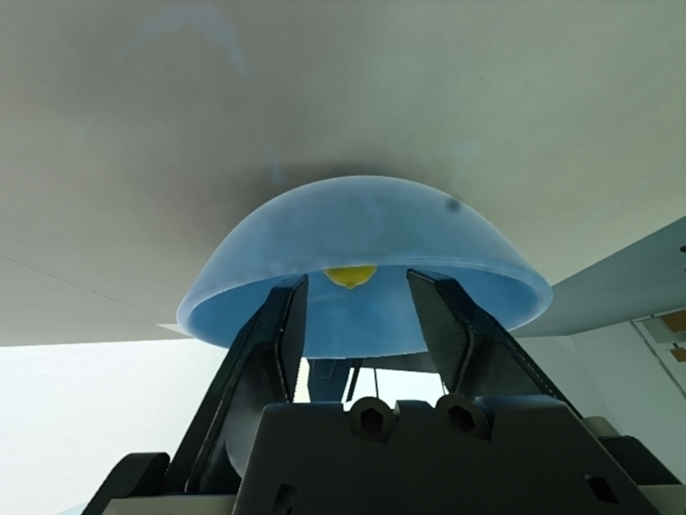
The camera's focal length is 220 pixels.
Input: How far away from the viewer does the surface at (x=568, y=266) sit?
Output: approx. 17.0 centimetres
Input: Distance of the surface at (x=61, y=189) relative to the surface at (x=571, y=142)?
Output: approx. 20.6 centimetres
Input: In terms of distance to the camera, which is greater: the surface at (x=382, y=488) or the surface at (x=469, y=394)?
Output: the surface at (x=469, y=394)
